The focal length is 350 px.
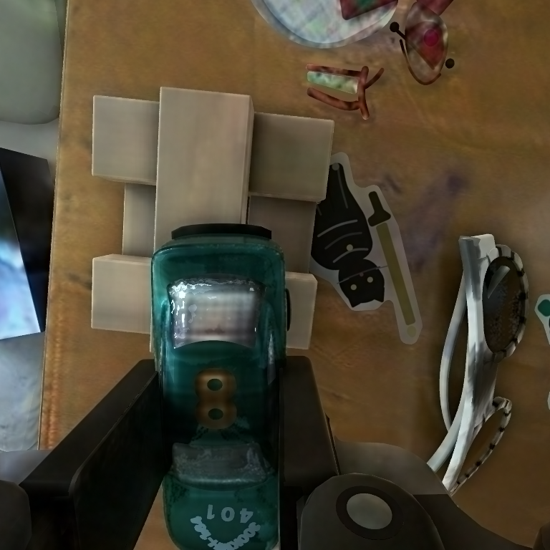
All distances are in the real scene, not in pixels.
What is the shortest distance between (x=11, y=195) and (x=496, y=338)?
74.5 centimetres

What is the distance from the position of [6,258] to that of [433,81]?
0.72m

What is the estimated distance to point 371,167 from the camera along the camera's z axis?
15.3cm

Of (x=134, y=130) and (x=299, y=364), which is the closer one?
(x=299, y=364)

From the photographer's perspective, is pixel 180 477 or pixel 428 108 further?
pixel 428 108

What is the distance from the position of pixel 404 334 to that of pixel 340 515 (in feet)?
0.48

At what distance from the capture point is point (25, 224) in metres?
0.63

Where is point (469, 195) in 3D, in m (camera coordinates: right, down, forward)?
(0.087, -0.035, 0.155)

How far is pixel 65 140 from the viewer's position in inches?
5.96

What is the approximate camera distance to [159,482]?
66 millimetres

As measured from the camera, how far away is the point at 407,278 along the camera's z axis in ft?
0.53

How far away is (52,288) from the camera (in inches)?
6.36

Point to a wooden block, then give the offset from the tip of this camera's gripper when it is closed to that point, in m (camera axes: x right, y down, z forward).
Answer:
[277, 157], offset (0.011, -0.065, 0.032)

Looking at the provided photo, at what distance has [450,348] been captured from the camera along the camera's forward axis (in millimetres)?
152

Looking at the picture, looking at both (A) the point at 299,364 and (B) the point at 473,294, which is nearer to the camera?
(A) the point at 299,364

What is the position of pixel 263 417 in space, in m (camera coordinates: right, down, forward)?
(-0.002, 0.025, 0.062)

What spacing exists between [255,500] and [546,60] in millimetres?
196

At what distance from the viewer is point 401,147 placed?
5.98 inches

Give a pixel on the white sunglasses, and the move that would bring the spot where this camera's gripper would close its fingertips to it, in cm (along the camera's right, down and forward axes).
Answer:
[499,293], offset (10.0, -2.1, 6.2)
